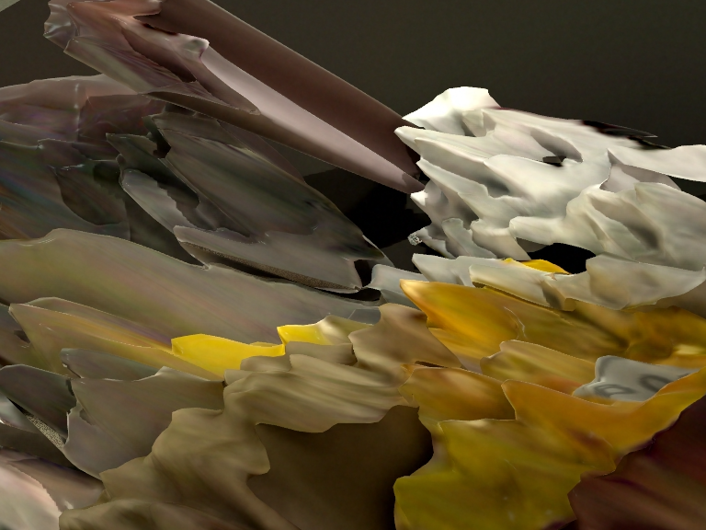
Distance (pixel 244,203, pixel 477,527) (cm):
15.5
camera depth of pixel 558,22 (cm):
64.2
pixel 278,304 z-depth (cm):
48.5
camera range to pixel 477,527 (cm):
38.4
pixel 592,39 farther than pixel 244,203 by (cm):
13.7
